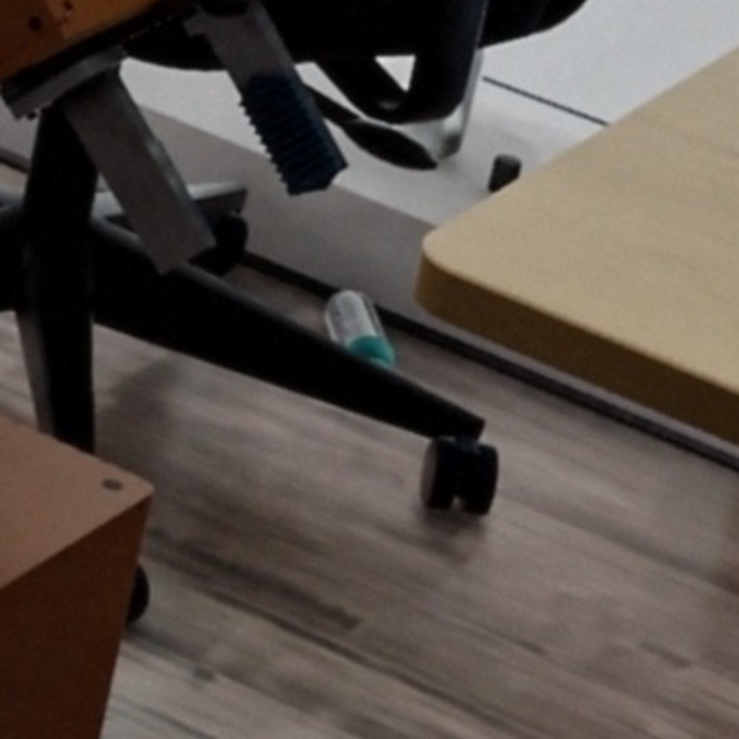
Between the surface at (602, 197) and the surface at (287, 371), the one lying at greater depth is the surface at (287, 371).
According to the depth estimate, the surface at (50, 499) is 2.29 m from the camera.
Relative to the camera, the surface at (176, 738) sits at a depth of 2.60 m.
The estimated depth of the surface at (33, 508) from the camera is 2.27 m.
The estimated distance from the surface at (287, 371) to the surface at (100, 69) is 1.57 m.
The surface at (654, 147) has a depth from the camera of 1.70 m.
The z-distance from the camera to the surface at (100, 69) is 1.38 m.
